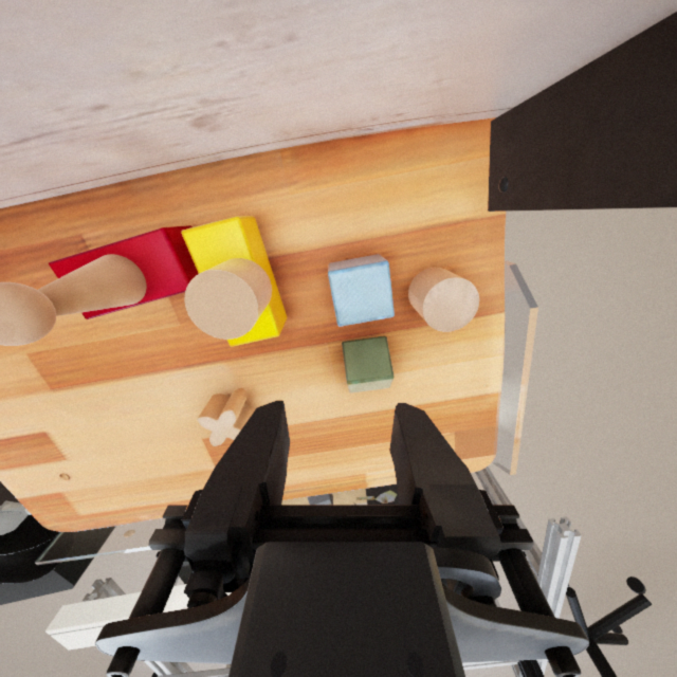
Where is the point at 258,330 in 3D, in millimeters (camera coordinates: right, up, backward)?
(-42, 4, -148)

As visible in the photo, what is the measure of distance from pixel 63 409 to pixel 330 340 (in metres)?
0.197

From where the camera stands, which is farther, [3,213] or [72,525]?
[72,525]

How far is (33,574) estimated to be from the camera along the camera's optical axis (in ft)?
1.032

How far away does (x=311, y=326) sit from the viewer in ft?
0.588

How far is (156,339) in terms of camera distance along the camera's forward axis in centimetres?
18.0

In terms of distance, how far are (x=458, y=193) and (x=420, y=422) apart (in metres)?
0.123

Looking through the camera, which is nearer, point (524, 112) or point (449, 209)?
point (524, 112)

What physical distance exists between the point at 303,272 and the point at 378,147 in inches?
2.92

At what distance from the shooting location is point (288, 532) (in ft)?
0.244

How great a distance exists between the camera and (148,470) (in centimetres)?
22.6

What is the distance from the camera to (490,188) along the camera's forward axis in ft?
0.487

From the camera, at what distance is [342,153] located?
0.142 metres

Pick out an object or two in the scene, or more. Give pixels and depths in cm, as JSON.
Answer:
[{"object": "wooden cylinder", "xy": [240, 304], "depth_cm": 11.1}, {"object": "blue cube", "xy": [353, 293], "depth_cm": 14.1}, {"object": "green triangular block", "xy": [370, 357], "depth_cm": 17.8}]

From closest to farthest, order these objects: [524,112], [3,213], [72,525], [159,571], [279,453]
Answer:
[159,571] < [279,453] < [524,112] < [3,213] < [72,525]

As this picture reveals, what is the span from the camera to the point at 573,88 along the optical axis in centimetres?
9.2

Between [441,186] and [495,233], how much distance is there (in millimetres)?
41

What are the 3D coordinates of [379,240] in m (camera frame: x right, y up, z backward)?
(0.023, 0.055, -0.159)
